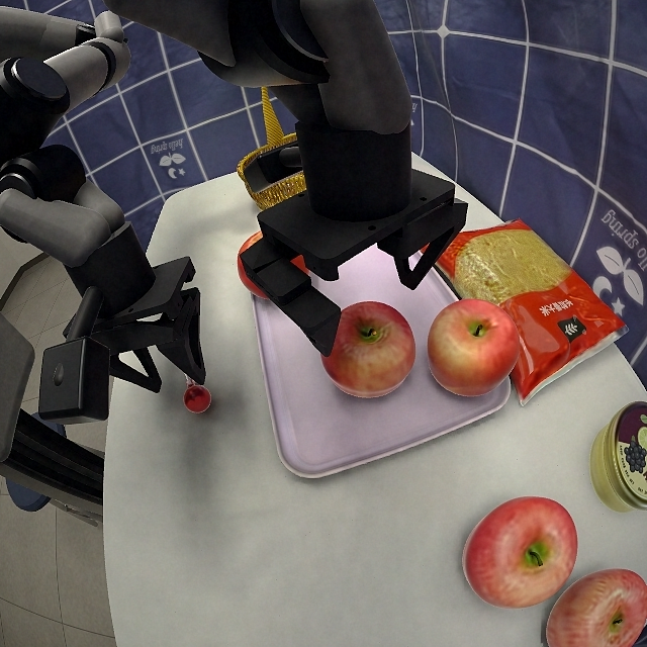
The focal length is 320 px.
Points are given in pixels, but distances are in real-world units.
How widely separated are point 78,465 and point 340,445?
0.50 metres

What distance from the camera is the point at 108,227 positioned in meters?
0.16

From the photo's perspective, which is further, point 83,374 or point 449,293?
point 449,293

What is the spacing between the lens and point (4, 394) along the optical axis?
21.6 centimetres

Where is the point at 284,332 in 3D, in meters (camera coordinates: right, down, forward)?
(-0.042, 0.009, 0.341)

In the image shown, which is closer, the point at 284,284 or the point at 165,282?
the point at 284,284

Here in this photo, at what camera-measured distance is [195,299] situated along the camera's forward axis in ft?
0.75

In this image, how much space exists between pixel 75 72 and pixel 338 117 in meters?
0.23

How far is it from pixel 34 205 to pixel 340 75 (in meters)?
0.17

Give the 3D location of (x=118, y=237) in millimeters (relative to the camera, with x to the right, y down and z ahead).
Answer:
(-127, -54, 162)

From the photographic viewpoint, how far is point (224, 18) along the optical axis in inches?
2.43

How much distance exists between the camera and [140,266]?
0.18 m

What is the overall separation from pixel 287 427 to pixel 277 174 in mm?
205

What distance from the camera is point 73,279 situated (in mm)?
158

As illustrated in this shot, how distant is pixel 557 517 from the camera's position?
0.13m

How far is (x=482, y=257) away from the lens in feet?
1.04

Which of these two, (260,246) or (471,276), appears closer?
(260,246)

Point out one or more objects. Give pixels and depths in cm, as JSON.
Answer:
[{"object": "red apple", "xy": [386, 335], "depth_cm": 24.3}, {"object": "red lollipop", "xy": [200, 403], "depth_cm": 27.7}, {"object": "round candy tin", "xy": [599, 468], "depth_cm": 17.4}]
